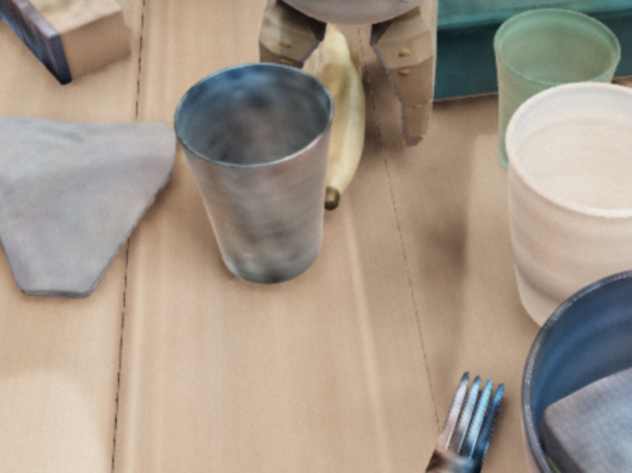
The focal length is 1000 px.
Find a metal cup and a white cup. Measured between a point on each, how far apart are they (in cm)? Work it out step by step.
Metal cup: pixel (240, 153), depth ≈ 53.3 cm
White cup: pixel (593, 212), depth ≈ 42.3 cm
Offset in the image plane ≈ 17.2 cm
Depth offset = 53.3 - 42.3 = 11.0 cm
Straight-line distance = √(offset in the image plane² + depth offset²) = √(17.2² + 11.0²) = 20.4 cm
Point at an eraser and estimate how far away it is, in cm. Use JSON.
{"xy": [83, 30], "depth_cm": 63.2}
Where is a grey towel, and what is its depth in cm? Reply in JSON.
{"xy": [108, 184], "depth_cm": 56.8}
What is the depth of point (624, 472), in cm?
38.2
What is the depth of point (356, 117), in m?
0.588
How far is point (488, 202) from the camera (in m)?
0.577
